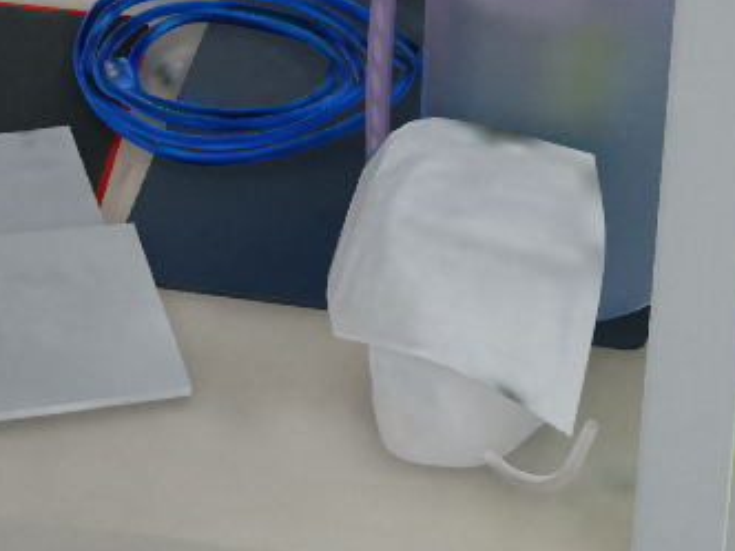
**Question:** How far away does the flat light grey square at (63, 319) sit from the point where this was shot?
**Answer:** 6.8 feet, roughly.

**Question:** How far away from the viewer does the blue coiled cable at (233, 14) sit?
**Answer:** I'd say 7.4 feet.

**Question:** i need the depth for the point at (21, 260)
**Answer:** Approximately 6.9 feet.

